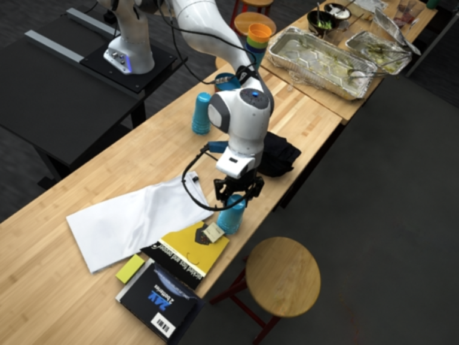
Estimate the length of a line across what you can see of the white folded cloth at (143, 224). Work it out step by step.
True size: about 18.8 cm
Edge pixels: (129, 193), (153, 244)
Apparent size = sqrt((153 - 129)^2 + (244 - 193)^2) = 56 px
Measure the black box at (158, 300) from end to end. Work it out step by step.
True size: about 16.3 cm
Edge pixels: (136, 280), (182, 321)
Apparent size = sqrt((182 - 136)^2 + (321 - 280)^2) = 62 px
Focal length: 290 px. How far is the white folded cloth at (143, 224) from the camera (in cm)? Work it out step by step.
Distance = focal length * true size / apparent size = 290 * 18.8 / 56 = 97.4 cm
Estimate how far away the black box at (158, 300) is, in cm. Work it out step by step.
Distance = focal length * true size / apparent size = 290 * 16.3 / 62 = 76.2 cm
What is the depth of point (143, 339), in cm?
76.6
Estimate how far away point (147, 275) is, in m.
0.799
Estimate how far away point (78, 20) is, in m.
1.464
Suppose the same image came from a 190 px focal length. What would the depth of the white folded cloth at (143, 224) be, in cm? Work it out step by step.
Distance = focal length * true size / apparent size = 190 * 18.8 / 56 = 63.8 cm
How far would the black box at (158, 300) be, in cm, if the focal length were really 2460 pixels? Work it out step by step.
Distance = focal length * true size / apparent size = 2460 * 16.3 / 62 = 646.7 cm
